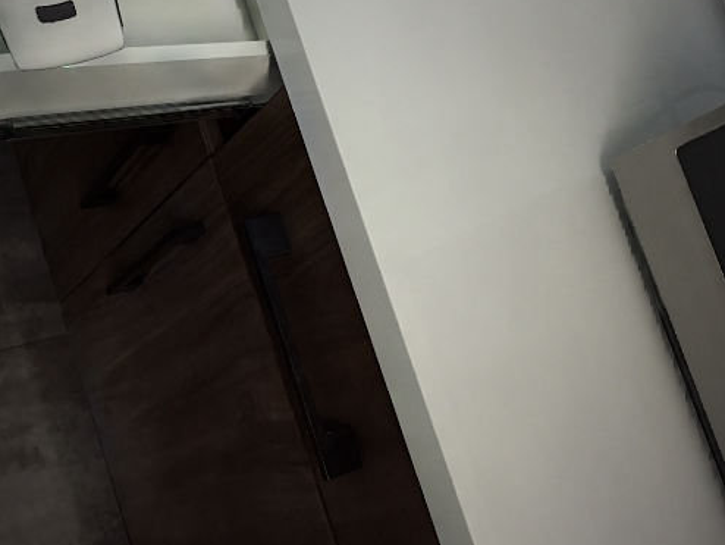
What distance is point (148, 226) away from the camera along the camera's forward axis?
92.8 cm

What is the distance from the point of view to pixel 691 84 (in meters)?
0.889

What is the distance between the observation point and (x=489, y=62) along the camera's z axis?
728 mm

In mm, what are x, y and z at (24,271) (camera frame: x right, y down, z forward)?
(-525, -2, 1326)

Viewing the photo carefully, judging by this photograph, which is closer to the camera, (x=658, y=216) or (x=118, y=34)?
(x=118, y=34)

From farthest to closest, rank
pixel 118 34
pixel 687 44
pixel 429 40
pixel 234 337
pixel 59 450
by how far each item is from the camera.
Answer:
pixel 59 450, pixel 687 44, pixel 234 337, pixel 429 40, pixel 118 34

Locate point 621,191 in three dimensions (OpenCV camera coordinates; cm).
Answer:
(22.5, -7.0, 74.0)

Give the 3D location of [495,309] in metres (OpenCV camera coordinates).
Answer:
(0.102, 0.028, 0.653)

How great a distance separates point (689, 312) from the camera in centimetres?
71.2

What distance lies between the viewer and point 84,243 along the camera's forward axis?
1103mm

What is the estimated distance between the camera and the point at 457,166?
673 millimetres

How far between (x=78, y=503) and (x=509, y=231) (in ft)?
2.909

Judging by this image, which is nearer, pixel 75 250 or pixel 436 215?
pixel 436 215

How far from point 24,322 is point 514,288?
2.957ft

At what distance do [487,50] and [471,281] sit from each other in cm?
21.4

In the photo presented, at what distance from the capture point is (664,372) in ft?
2.425

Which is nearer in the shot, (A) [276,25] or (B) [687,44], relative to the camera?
(A) [276,25]

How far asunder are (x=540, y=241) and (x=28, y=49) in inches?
16.25

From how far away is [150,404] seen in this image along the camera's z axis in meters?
1.032

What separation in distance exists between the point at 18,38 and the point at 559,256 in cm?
44.1

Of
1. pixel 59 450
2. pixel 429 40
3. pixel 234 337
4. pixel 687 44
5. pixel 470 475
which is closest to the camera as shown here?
pixel 470 475

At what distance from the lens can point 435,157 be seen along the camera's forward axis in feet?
2.175

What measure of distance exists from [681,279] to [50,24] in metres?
0.519
